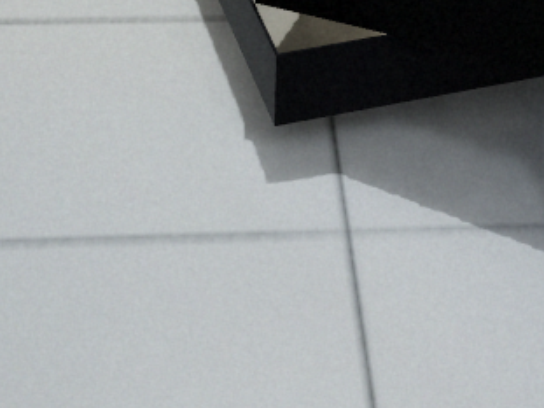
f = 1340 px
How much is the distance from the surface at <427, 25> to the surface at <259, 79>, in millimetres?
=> About 157 mm.
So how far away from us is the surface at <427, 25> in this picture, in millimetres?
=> About 1043 mm.
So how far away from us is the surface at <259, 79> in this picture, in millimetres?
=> About 1121 mm.
